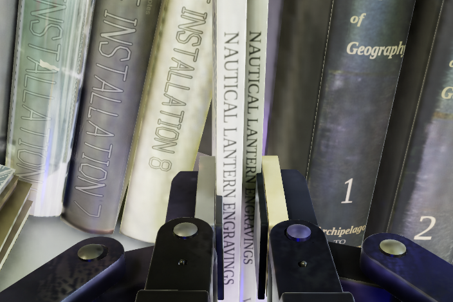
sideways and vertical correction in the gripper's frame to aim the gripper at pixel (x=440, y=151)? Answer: right by 0.105 metres and down by 0.042 metres
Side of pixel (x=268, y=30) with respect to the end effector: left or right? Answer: right
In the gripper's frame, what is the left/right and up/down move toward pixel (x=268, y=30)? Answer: right by 0.034 metres and down by 0.042 metres
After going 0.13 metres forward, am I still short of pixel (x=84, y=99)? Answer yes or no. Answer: yes
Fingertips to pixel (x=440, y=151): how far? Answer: 0.154 metres
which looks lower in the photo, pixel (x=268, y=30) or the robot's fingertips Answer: the robot's fingertips
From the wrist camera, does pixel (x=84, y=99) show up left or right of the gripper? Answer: left
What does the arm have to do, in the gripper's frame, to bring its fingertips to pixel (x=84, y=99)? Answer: left by 0.095 metres, down by 0.045 metres and forward by 0.185 metres
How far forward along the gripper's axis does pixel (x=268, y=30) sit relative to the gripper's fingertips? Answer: 0.355 metres
